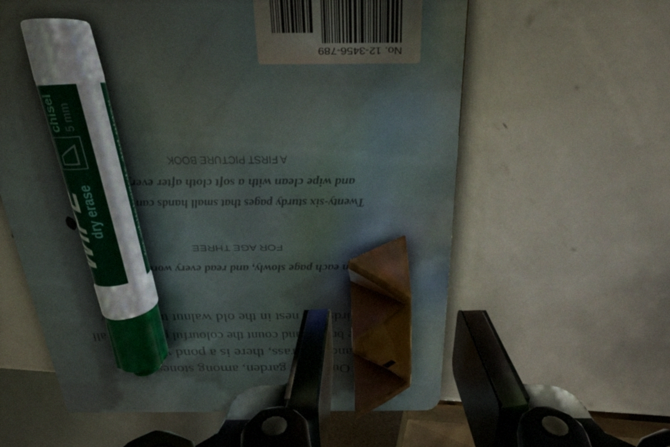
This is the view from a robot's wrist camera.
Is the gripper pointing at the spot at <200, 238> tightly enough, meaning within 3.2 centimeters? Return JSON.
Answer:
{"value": false}
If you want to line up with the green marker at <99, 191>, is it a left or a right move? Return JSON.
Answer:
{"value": "left"}
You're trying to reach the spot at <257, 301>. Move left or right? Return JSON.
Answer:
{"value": "left"}
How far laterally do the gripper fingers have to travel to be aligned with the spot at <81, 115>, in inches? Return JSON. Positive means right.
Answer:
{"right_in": -3.6}
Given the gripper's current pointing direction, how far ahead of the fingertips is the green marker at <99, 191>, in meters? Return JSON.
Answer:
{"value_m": 0.024}
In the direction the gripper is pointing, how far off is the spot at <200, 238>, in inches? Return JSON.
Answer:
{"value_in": 1.6}
